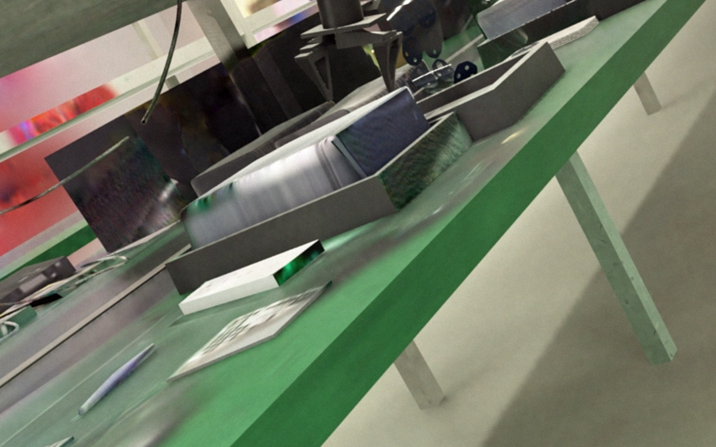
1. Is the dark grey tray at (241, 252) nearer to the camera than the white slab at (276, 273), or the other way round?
white slab
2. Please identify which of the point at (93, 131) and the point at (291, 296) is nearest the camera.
point at (291, 296)
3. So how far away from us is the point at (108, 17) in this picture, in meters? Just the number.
1.95
